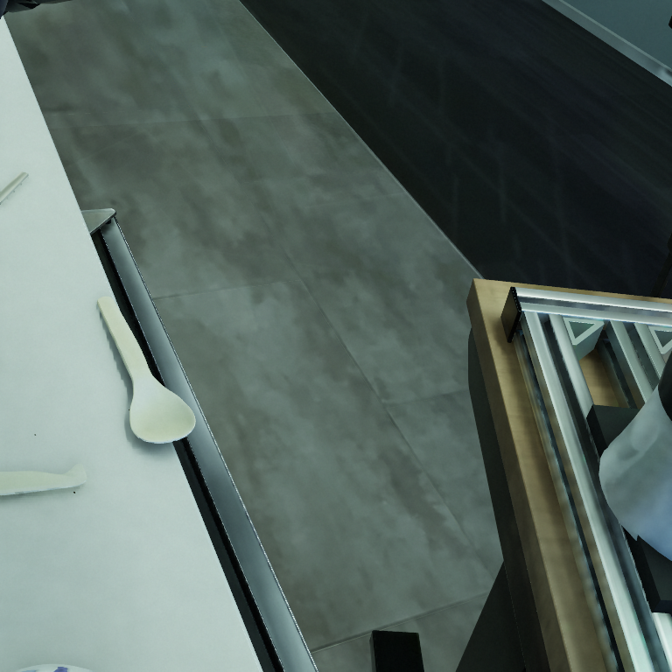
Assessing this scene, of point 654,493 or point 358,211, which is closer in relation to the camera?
point 654,493

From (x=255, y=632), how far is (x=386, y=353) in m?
1.477

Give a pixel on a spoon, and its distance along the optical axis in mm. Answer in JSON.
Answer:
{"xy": [150, 420], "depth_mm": 513}

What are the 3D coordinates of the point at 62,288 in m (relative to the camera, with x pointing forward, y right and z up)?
(0.599, -0.187, 0.033)

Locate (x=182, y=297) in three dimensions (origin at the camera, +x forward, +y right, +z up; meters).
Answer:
(1.995, -0.350, 0.089)

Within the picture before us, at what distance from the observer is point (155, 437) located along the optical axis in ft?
1.638

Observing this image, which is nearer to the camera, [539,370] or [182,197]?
[539,370]

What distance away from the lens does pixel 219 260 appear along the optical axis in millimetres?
2125

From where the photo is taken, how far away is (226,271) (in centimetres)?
209.4

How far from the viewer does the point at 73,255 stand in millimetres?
629

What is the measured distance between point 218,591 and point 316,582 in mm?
1066

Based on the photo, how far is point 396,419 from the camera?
5.877 ft

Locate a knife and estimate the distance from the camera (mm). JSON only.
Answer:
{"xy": [34, 482], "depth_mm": 465}

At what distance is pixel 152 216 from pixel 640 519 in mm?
1839

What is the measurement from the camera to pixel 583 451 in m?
0.657

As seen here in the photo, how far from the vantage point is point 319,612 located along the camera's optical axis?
1.420 metres

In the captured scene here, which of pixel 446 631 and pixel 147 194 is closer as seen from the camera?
pixel 446 631

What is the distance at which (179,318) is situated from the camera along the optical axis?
193.6 centimetres

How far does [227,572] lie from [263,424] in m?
1.214
